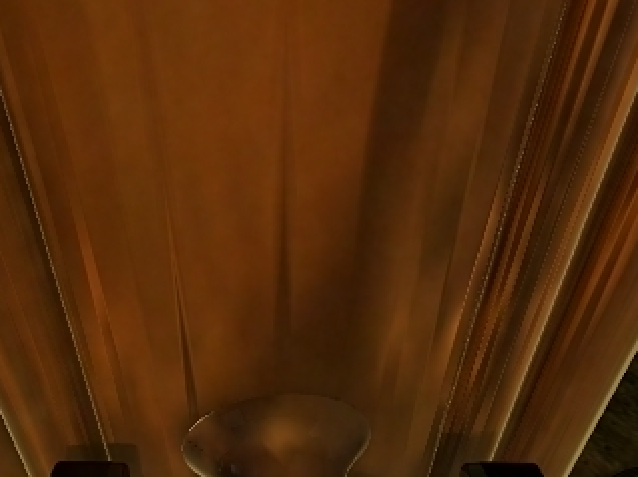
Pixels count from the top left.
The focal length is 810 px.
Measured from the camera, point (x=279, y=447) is 7.5 centimeters away.
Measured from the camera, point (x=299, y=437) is 7.6 centimeters away.
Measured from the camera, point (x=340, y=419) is 7.8 centimeters away.
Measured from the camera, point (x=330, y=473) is 7.6 centimeters away.
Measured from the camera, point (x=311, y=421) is 7.6 centimeters away.
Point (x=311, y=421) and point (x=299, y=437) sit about 0.2 centimeters from each other.
